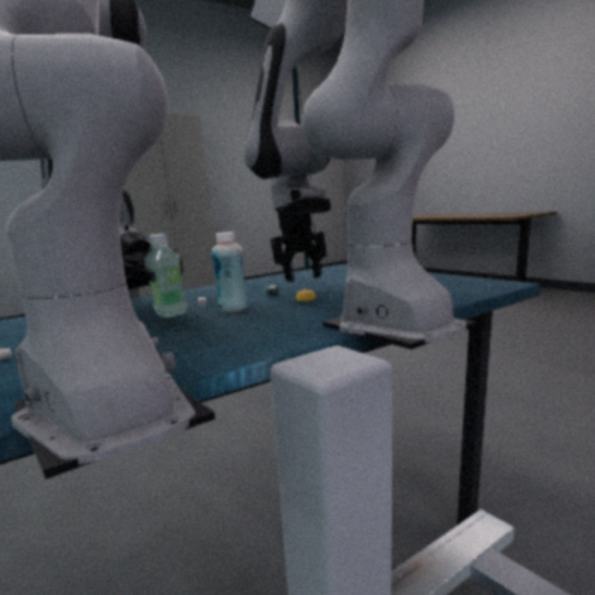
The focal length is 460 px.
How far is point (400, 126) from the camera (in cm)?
69.9
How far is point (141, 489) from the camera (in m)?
1.684
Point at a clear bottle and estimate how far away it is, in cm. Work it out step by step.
Pixel: (166, 290)
Endpoints: (159, 245), (171, 316)
Size in the image = sqrt((171 - 159)^2 + (316 - 245)^2) = 72 px
True size ≈ 14.0 cm
Distance from the camera = focal length * true size / size in the image = 460 * 14.0 / 72 = 89.4 cm
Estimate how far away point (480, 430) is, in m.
1.244
